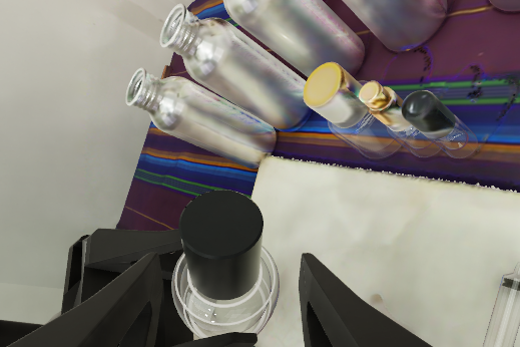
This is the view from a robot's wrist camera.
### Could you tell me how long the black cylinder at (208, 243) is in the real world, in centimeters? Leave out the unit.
4.0

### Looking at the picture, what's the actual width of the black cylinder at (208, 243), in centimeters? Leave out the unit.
2.5

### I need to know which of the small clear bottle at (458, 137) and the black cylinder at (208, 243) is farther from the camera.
small clear bottle

